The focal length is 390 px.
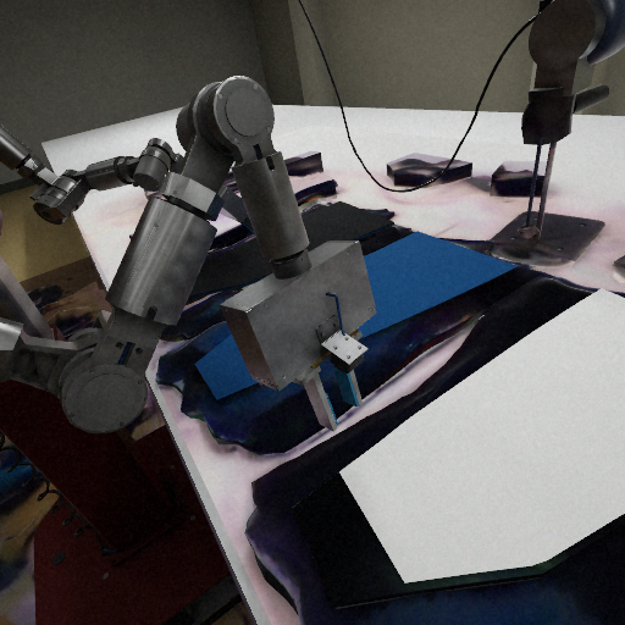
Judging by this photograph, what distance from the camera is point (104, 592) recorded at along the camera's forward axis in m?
0.85

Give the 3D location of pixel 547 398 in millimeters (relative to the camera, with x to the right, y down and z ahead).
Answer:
(285, 104, 477)

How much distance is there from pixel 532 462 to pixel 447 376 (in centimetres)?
15.2

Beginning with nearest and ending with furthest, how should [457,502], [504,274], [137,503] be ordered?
1. [457,502]
2. [504,274]
3. [137,503]

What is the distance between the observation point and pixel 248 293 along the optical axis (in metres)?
0.34

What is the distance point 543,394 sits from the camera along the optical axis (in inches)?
18.97

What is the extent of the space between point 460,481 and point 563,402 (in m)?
0.17

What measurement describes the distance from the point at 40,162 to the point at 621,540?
3.683ft

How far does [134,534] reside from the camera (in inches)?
35.36

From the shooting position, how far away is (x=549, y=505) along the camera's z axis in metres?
0.38

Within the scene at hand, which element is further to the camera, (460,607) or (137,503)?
(137,503)

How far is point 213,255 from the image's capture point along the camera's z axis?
1022mm

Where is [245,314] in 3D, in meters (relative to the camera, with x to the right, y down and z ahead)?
(-0.053, 0.001, 0.312)

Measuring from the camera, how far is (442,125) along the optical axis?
1.88 m

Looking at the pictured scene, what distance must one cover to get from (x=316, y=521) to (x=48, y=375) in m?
0.29

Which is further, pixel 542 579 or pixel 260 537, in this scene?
pixel 260 537

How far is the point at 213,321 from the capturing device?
2.547 feet
